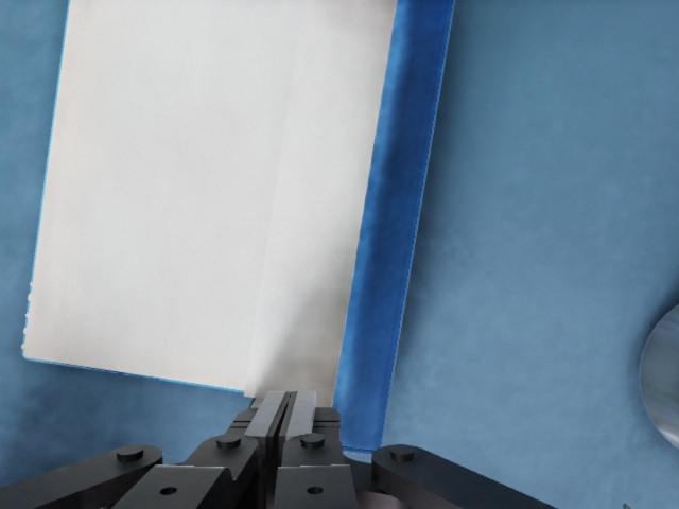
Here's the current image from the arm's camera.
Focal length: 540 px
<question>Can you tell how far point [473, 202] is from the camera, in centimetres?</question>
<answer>20.6 cm.</answer>
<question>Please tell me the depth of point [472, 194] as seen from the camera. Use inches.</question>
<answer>8.1 in.</answer>
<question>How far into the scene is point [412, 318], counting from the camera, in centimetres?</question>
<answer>20.8 cm.</answer>
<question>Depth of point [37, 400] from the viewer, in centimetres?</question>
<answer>21.1 cm.</answer>
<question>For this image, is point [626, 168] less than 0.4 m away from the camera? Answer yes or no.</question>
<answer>Yes.</answer>
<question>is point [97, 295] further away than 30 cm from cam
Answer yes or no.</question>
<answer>No.</answer>
